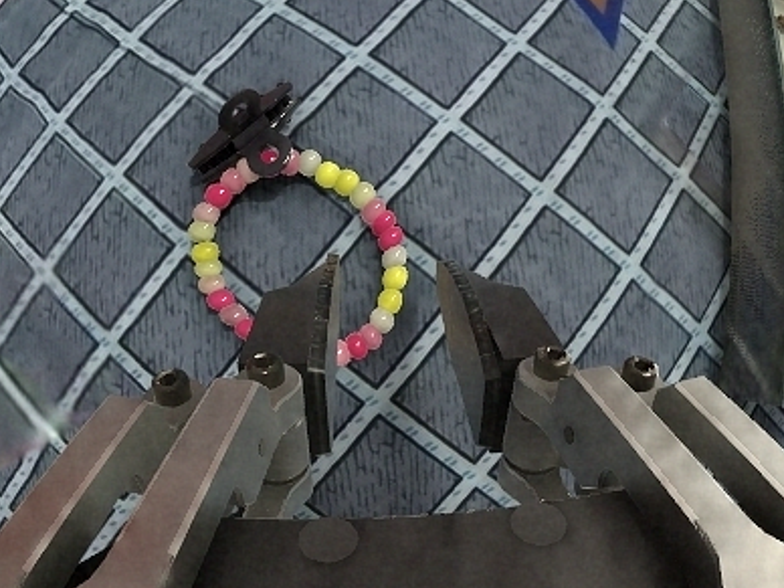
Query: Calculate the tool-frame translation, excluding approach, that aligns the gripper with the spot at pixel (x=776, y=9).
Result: Right: 0.197 metres, up: 0.105 metres.
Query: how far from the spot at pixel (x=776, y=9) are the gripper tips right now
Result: Approximately 0.237 metres.
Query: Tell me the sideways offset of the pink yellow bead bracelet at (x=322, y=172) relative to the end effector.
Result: Left: 0.019 metres.
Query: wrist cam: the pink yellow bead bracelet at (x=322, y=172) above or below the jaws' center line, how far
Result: Up: 0.021 metres.
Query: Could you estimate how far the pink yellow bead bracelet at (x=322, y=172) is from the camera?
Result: Approximately 0.151 metres.
